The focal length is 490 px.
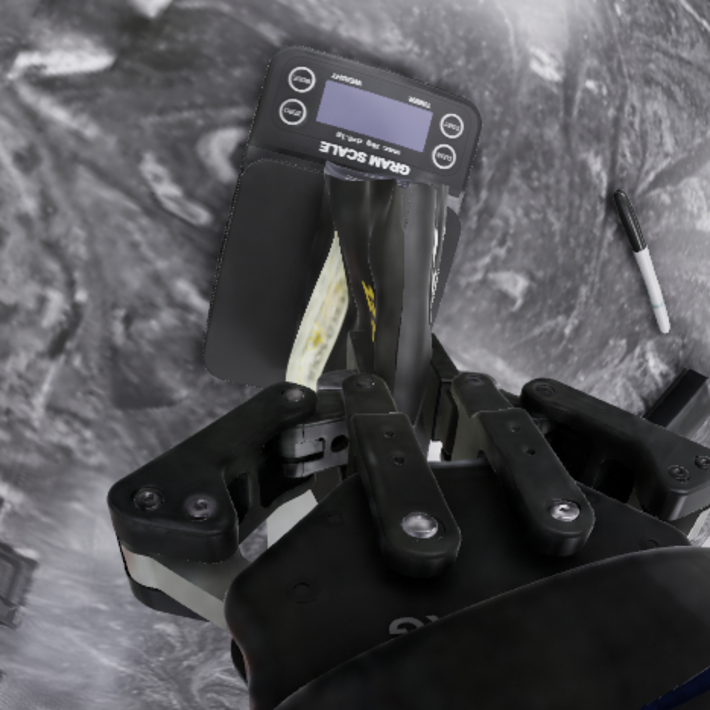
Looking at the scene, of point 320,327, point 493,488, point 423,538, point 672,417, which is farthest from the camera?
point 672,417

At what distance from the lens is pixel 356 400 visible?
0.376 feet

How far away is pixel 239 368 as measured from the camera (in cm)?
27.5

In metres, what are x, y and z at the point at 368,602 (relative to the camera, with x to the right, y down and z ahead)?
(0.003, 0.036, 0.065)

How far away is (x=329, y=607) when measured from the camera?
64mm

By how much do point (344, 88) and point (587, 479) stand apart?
0.743ft

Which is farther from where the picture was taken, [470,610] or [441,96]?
[441,96]

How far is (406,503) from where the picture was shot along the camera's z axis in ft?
0.251

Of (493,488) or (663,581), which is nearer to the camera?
(663,581)

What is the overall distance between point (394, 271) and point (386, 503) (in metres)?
0.062

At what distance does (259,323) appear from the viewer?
26.7cm

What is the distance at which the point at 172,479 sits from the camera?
0.273 ft

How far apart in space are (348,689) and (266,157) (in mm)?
253

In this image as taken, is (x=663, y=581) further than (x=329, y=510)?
No

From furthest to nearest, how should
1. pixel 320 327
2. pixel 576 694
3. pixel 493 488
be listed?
pixel 320 327 > pixel 493 488 > pixel 576 694

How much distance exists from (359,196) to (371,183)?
0.016 meters

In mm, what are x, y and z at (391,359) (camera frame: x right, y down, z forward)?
(10, 1, 130)

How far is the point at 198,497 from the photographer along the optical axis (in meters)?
0.079

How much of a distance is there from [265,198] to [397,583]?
215 mm

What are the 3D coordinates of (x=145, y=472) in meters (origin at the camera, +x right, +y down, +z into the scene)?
(-0.038, 0.022, 0.084)

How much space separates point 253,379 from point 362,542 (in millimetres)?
211

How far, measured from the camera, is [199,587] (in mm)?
71

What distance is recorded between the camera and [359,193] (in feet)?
0.492
